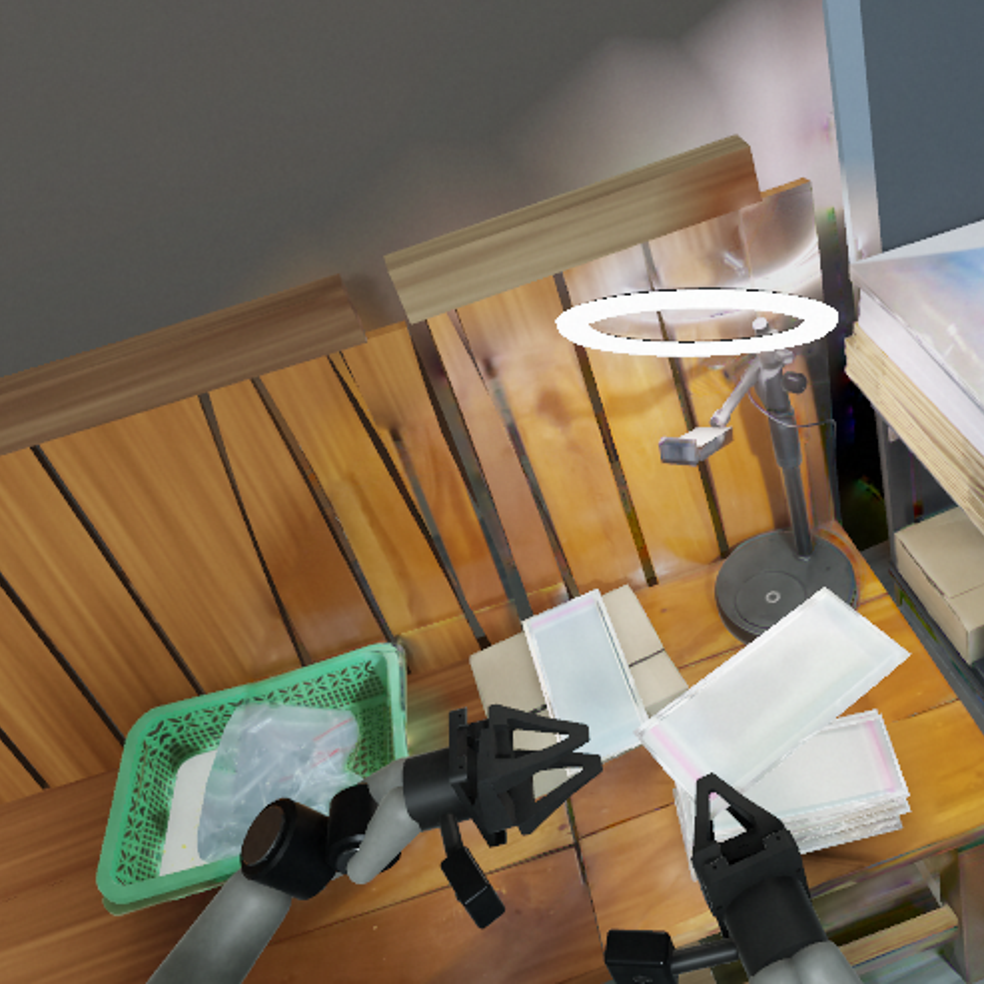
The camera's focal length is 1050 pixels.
How long is the packet at pixel [747, 705] in actual size, in centimeters? Roughly is fine. Tell me briefly. -> About 20 cm, I think.
Camera-to-packet at pixel [747, 705] range, in centimeters? Roughly is fine. Tell me briefly. -> 82 cm, roughly.
What's the spatial distance between the packet at pixel [747, 705] and the black lamp stand at pixel [701, 440], in centimeters? Roughly is fine. Answer in a sentence. -> That's roughly 25 cm.
